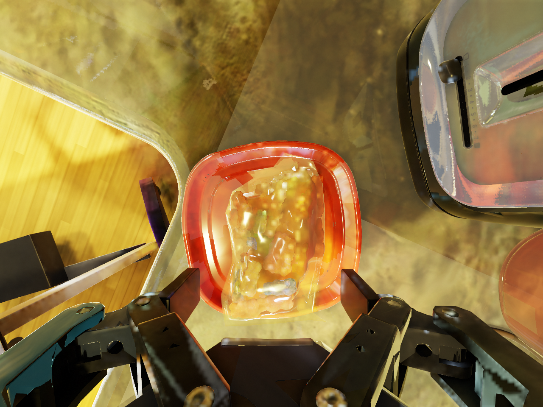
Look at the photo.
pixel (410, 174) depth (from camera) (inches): 7
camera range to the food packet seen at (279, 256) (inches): 7
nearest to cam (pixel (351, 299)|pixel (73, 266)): pixel (351, 299)
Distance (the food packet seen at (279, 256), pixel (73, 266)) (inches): 53
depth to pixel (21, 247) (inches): 37
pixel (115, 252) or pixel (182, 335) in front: pixel (182, 335)
